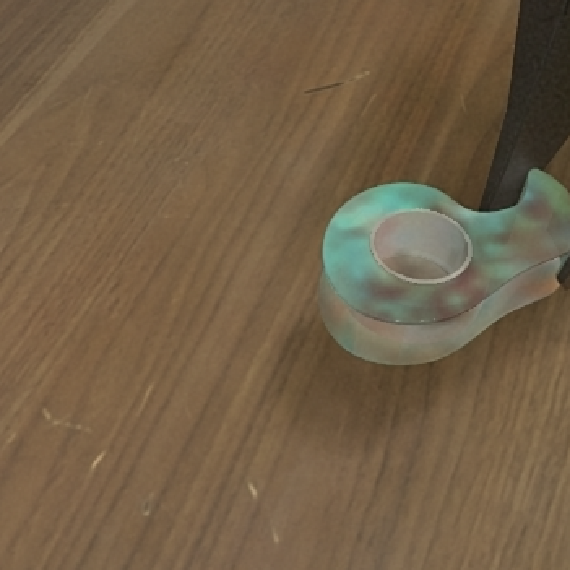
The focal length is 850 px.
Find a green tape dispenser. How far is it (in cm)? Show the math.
Position in the image: (411, 257)
Opposite edges: (318, 282), (568, 257)
Span in the image = √((568 − 318)² + (282 − 257)²) = 251 px
Physical span ≈ 7.2 cm
Distance from the camera = focal length × physical span ÷ span in the image = 850 × 7.2 ÷ 251 = 24.4 cm
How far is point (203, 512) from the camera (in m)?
0.281
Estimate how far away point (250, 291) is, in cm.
33.6
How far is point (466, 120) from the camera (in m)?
0.406
